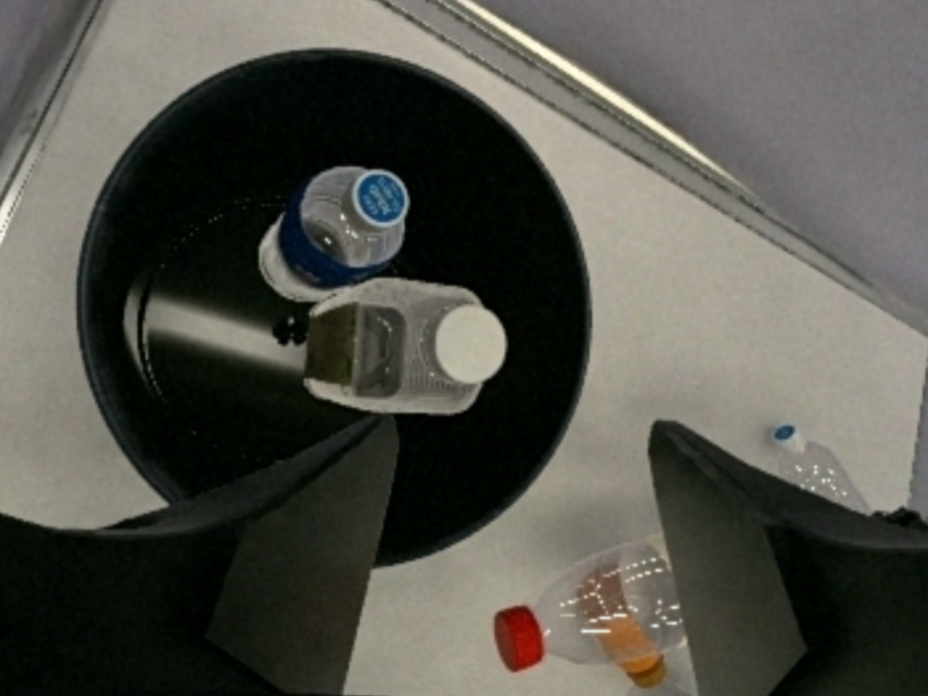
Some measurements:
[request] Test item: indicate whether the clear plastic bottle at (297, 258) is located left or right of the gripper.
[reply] left
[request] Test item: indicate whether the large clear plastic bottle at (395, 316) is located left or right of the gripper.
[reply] left
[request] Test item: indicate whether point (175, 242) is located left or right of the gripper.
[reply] left
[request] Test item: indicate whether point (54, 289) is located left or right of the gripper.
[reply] left
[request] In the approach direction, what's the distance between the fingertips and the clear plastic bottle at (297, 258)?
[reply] 18.8 centimeters
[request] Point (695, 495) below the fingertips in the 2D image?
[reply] yes
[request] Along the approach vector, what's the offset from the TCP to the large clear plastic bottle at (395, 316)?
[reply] 13.8 centimeters
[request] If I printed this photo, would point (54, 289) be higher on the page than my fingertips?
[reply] yes
